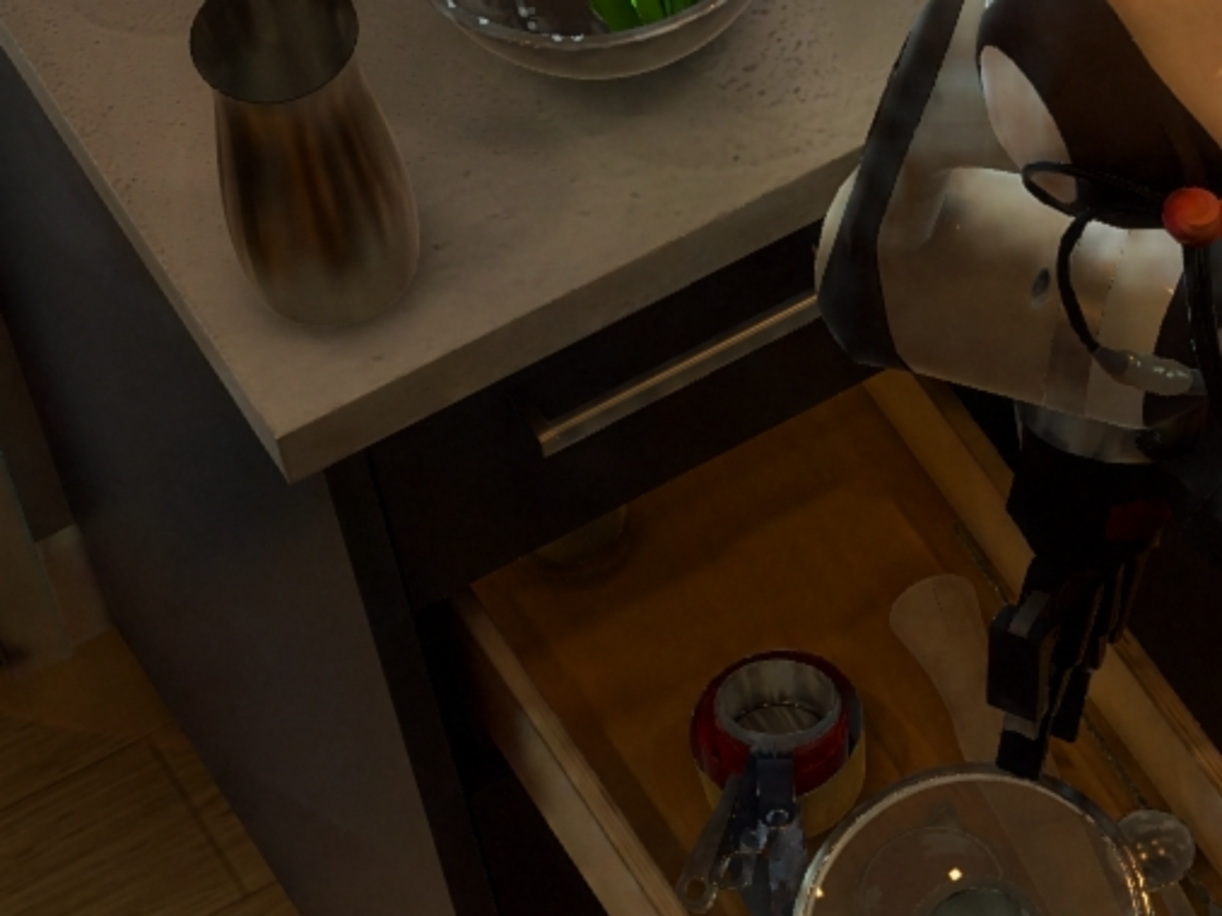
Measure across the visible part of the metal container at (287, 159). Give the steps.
Real size ≈ 8.0 cm
Endpoints: (219, 174), (395, 138)
Size in pixels = √((395 - 219)² + (174 - 138)²) = 180 px
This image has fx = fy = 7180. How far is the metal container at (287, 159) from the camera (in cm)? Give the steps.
Depth = focal length · real size / size in pixels = 7180 · 8.0 / 180 = 319.1 cm
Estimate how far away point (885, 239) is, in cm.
307.5
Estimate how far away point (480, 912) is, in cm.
363.8
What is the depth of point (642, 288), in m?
3.309
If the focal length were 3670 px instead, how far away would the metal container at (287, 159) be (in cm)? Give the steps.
Depth = focal length · real size / size in pixels = 3670 · 8.0 / 180 = 163.1 cm
